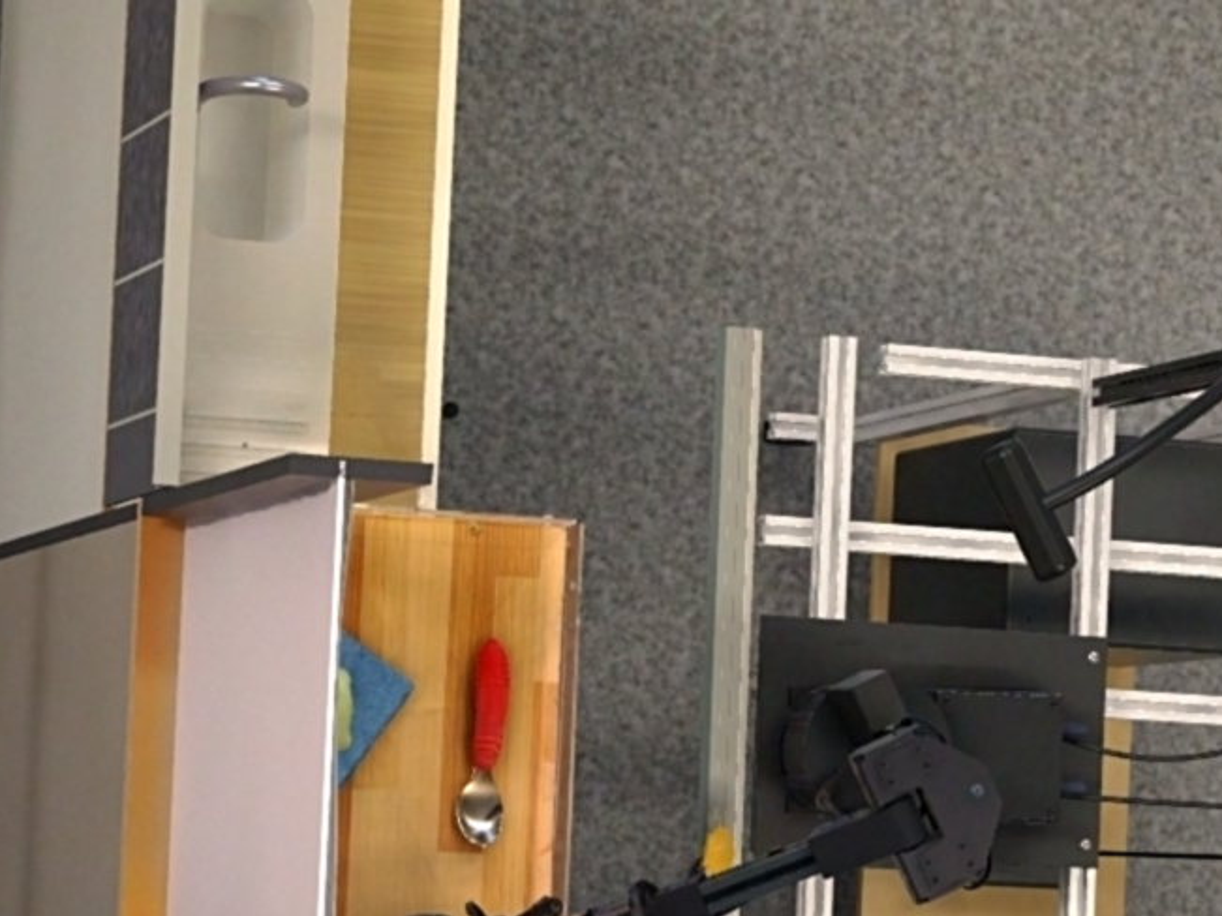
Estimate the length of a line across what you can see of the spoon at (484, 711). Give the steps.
Actual span ≈ 13.7 cm
Endpoints: (477, 844), (489, 640)
Span in pixels = √((489 - 477)² + (844 - 640)²) = 204 px
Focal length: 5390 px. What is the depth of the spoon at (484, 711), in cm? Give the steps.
Depth = focal length · actual span / span in pixels = 5390 · 13.7 / 204 = 362.0 cm
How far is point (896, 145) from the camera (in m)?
4.363
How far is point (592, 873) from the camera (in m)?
4.262
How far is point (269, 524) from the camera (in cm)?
332.0
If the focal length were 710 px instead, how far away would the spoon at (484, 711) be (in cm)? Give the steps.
Depth = focal length · actual span / span in pixels = 710 · 13.7 / 204 = 47.7 cm
